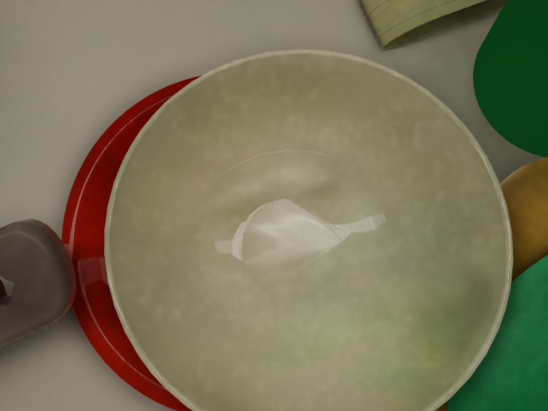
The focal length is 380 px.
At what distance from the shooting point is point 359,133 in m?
0.103

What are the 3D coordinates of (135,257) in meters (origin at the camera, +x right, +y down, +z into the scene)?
(-0.032, 0.012, 0.083)

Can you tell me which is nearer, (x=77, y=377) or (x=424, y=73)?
(x=77, y=377)

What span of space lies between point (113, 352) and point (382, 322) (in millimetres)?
72

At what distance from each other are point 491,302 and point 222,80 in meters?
0.073

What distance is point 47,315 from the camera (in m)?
0.075

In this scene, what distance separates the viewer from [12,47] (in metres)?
0.120

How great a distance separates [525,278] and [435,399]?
32 mm

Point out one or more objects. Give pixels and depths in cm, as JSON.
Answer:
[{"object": "cream disc", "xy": [253, 200], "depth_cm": 11.2}]

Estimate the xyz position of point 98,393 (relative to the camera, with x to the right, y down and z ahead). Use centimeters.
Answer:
(-5.1, 5.5, 10.6)

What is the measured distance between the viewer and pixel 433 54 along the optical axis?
13.1cm

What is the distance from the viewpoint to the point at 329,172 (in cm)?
11.2

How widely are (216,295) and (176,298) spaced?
13 millimetres

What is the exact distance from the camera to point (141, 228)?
8.7cm

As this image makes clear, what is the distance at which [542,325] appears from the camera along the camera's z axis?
80 mm

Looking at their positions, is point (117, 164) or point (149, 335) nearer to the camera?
point (149, 335)

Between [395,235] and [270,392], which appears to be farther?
[395,235]

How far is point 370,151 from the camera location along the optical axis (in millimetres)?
104
